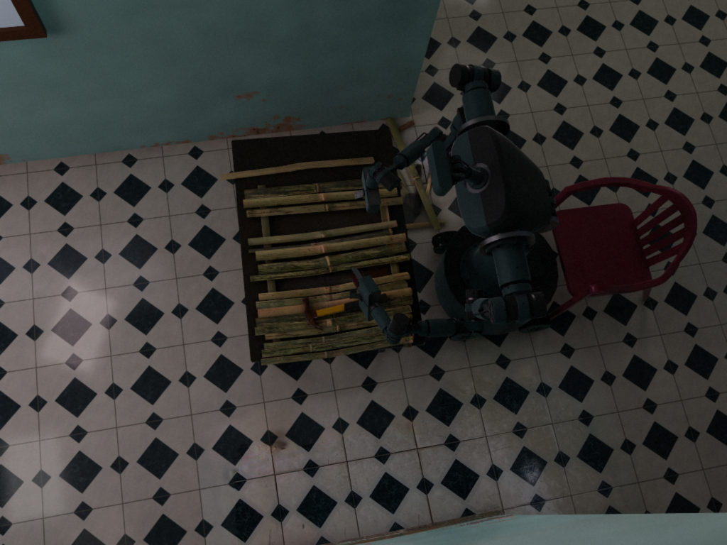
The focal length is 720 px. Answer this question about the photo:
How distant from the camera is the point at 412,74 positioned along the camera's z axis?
3177mm

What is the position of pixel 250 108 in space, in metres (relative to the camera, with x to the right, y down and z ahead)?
(-0.504, -0.728, 3.199)

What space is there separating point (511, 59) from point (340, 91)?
3.370ft

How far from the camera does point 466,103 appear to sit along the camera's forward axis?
226.6 centimetres

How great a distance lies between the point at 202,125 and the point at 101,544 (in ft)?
5.933

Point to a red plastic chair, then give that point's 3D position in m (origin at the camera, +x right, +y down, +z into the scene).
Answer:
(612, 263), at (1.064, -0.038, 3.074)

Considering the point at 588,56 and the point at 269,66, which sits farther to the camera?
the point at 588,56

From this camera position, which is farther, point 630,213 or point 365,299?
point 630,213

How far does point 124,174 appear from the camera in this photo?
3.297m

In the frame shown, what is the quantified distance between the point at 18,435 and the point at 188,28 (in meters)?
1.740

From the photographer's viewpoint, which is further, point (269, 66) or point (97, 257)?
point (97, 257)

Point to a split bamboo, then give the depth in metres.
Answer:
(270, 326), 2.594 metres

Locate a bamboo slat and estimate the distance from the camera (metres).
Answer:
[234, 174], 2.787 metres

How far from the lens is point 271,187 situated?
9.077 feet

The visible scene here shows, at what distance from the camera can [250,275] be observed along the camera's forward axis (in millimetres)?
2669

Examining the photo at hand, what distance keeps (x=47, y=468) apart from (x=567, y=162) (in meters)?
2.696

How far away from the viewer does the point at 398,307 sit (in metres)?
2.657

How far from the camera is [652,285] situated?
284.5cm

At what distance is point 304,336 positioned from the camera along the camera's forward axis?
2614 millimetres

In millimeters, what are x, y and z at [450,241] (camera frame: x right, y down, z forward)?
(368, -131, 3045)
